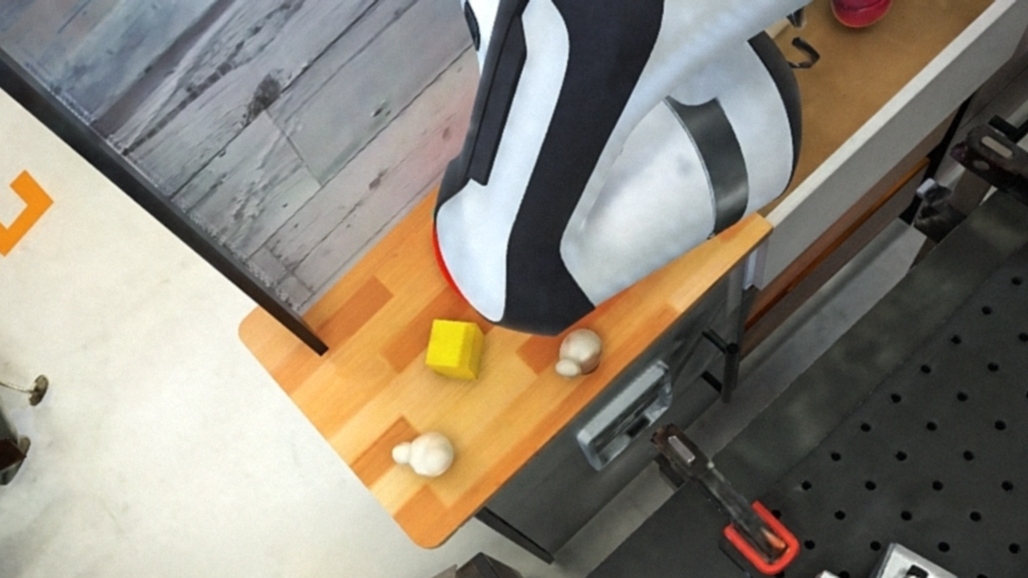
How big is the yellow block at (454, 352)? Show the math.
True span ≈ 5.1 cm
Endpoints: (450, 377), (460, 321)
Span in pixels = √((460 − 450)² + (377 − 321)²) = 57 px
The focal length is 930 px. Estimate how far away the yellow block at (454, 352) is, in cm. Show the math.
Depth = focal length × true span ÷ span in pixels = 930 × 5.1 ÷ 57 = 83.2 cm
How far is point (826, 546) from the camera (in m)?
0.557
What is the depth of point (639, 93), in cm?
30.3
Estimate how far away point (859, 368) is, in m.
0.591
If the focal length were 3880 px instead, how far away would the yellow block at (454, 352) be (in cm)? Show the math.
Depth = focal length × true span ÷ span in pixels = 3880 × 5.1 ÷ 57 = 347.2 cm
